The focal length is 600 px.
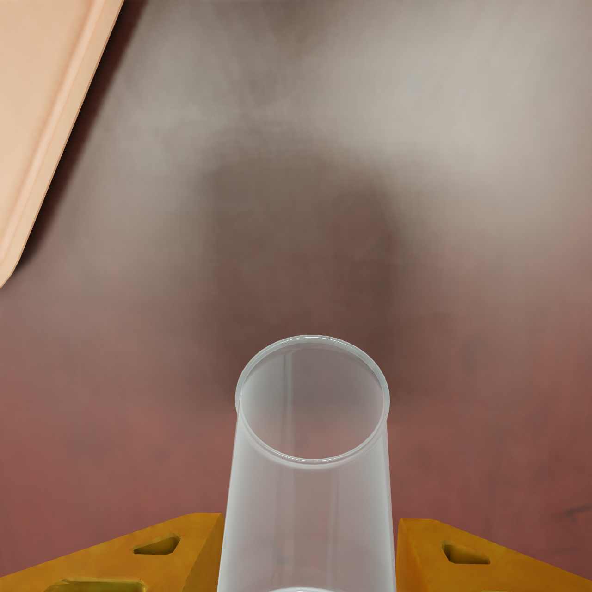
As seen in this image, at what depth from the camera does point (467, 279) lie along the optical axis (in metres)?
0.148

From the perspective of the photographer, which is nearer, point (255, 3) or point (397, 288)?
point (255, 3)

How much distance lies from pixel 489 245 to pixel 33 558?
0.166 m

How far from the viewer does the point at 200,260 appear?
14.8 centimetres

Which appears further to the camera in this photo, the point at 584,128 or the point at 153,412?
the point at 153,412

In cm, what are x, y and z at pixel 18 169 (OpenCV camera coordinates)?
(-6.3, -2.9, 13.8)

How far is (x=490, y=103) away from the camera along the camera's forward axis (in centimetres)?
13.1

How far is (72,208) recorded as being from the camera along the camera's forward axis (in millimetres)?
144

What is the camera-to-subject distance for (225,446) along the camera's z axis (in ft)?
0.558

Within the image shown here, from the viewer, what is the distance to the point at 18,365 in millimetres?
162

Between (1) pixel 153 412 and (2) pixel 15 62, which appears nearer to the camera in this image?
(2) pixel 15 62

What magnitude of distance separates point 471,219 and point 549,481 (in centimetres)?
8.3

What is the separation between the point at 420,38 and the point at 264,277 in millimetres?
64

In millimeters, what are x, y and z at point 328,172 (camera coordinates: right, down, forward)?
(7, -28, 138)

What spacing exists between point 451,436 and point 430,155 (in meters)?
0.078

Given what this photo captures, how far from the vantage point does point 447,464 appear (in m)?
0.170

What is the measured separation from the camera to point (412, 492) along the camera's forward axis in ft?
0.574

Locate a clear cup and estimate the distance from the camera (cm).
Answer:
(329, 527), 7.9 cm
